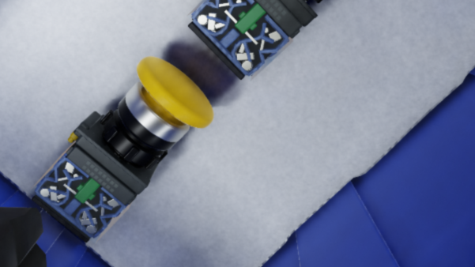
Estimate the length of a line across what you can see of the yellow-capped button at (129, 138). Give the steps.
Real size ≈ 8.2 cm
Endpoints: (54, 218), (188, 78)
Apparent size = √((188 - 54)² + (218 - 78)²) = 194 px
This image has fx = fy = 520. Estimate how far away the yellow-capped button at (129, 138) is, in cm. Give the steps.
Depth = focal length · real size / apparent size = 520 · 8.2 / 194 = 22.0 cm
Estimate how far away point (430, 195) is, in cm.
18.9
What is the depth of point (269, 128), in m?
0.241
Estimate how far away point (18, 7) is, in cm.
22.9
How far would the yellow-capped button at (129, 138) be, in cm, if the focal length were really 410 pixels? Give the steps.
Depth = focal length · real size / apparent size = 410 · 8.2 / 194 = 17.3 cm
